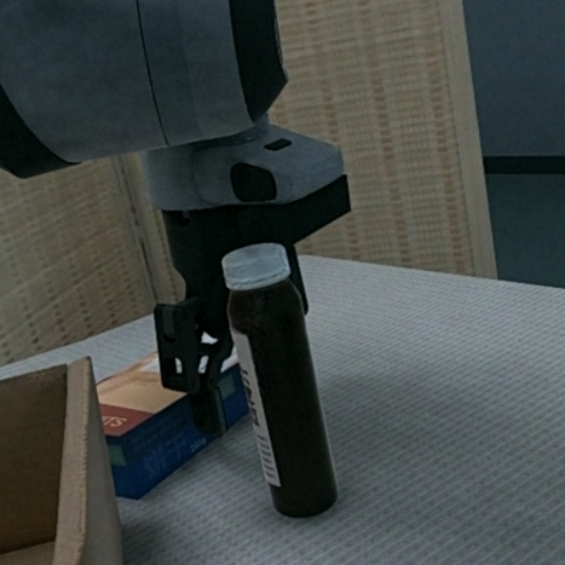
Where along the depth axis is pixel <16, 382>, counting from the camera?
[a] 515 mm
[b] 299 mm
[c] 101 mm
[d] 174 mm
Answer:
a
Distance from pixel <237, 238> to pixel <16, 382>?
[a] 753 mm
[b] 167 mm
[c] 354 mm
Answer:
b
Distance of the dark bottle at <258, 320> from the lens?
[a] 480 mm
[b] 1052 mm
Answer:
a
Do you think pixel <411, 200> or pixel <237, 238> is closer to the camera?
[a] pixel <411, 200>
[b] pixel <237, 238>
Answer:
b
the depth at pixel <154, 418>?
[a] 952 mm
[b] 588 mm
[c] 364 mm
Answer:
b
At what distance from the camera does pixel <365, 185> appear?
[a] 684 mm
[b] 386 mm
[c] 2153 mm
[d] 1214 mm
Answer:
d
